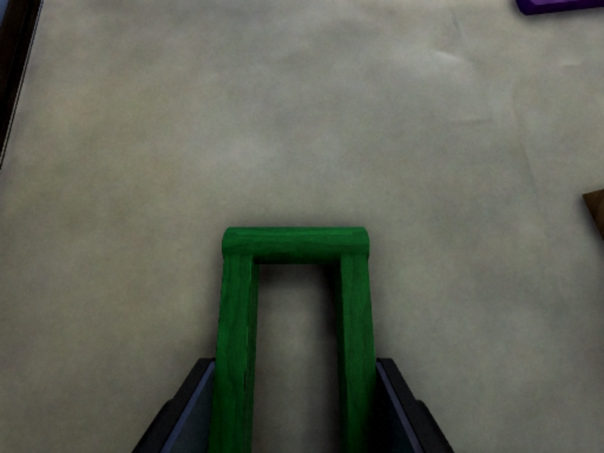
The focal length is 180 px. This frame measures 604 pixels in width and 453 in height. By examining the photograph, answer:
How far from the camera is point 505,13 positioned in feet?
0.44

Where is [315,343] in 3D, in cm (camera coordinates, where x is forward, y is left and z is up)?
(8.7, -0.7, -5.8)

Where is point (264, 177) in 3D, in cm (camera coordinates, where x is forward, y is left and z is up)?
(10.6, 2.2, 2.9)

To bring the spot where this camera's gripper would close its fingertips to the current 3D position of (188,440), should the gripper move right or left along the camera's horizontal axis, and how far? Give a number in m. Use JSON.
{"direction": "left", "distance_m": 0.031}

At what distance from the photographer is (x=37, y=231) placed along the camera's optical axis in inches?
3.88

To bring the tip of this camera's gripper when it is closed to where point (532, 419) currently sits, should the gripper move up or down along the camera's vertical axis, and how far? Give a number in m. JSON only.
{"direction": "down", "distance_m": 0.021}

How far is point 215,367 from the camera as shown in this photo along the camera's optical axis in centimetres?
6.8

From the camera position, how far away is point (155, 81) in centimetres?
12.0

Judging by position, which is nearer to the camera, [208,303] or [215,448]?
[215,448]

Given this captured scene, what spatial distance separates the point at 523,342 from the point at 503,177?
89 mm

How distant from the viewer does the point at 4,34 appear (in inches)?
4.46

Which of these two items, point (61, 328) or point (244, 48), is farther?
point (244, 48)

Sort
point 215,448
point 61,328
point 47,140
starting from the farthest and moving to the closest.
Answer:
point 47,140
point 61,328
point 215,448

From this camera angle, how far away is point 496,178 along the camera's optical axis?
10.6cm

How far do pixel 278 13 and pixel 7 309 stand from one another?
24.5 cm

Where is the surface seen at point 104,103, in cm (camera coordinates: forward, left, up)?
(11.6, 12.9, 8.0)

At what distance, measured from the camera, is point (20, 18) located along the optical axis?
0.399 ft

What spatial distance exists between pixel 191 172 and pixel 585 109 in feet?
0.84

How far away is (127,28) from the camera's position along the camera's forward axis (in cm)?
13.0

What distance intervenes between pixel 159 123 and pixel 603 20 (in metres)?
0.33

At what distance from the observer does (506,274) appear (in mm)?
94

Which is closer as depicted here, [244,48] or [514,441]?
[514,441]

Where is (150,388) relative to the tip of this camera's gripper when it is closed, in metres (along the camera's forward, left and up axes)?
(0.004, 0.068, -0.009)

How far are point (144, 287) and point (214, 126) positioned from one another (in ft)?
0.33

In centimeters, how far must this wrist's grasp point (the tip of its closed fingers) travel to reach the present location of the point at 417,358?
5.9

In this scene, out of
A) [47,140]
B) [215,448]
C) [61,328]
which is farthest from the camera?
[47,140]

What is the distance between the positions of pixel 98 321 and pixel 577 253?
0.25 metres
